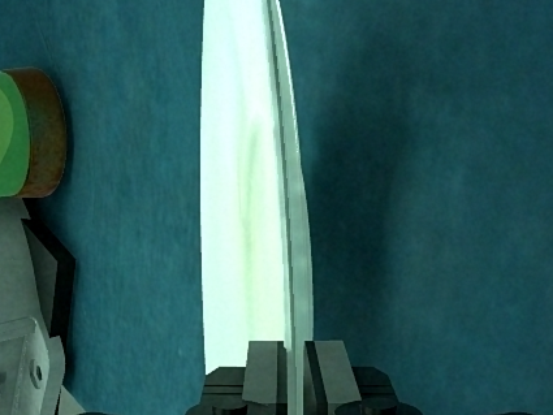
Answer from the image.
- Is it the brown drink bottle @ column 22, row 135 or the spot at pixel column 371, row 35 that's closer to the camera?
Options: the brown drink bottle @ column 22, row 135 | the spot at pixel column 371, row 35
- the spot at pixel column 371, row 35
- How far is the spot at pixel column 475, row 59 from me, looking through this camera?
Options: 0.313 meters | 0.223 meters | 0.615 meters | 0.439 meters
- 0.313 meters
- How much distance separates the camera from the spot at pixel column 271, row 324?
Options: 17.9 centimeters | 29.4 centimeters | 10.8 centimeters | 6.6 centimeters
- 29.4 centimeters
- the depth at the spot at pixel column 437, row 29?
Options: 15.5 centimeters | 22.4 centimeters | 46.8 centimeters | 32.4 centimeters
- 32.4 centimeters
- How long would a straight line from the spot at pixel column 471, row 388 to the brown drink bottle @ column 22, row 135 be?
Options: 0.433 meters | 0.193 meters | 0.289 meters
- 0.289 meters
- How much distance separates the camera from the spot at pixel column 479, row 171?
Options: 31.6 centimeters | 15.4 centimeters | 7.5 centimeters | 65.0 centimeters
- 31.6 centimeters
